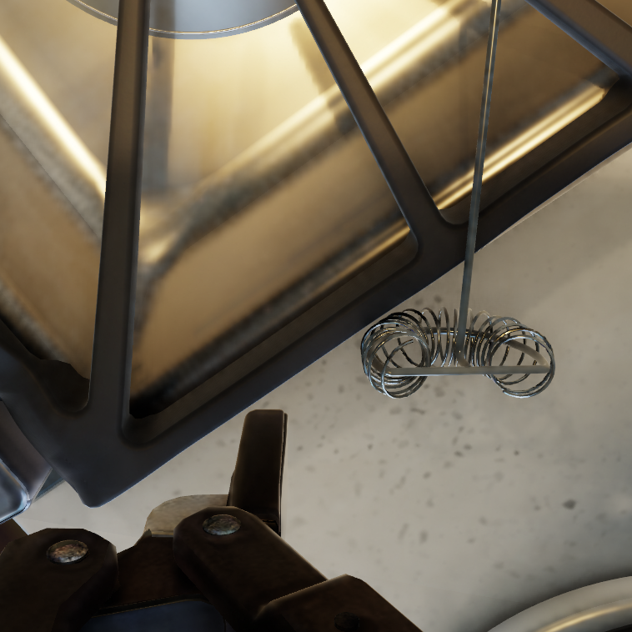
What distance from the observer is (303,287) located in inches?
10.84

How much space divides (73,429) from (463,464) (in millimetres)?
133

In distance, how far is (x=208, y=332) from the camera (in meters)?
0.284

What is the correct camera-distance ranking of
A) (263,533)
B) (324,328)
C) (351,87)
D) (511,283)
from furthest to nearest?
(511,283)
(324,328)
(351,87)
(263,533)

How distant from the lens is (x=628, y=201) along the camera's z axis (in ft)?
0.933

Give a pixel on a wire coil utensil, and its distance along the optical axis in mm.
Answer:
[421, 368], 236 mm

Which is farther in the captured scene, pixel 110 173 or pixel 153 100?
pixel 153 100

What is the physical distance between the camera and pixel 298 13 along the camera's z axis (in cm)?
29.6

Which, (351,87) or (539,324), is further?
(539,324)

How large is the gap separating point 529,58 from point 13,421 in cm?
19.4

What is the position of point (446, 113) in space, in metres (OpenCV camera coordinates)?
(0.040, -0.062, 0.283)

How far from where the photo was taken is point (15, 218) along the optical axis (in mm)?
289

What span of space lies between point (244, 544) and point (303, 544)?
0.215 meters

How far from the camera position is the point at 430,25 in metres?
0.297

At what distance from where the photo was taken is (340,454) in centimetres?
30.8

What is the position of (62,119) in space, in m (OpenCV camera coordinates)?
(-0.085, -0.065, 0.305)

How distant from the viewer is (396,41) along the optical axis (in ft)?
0.980
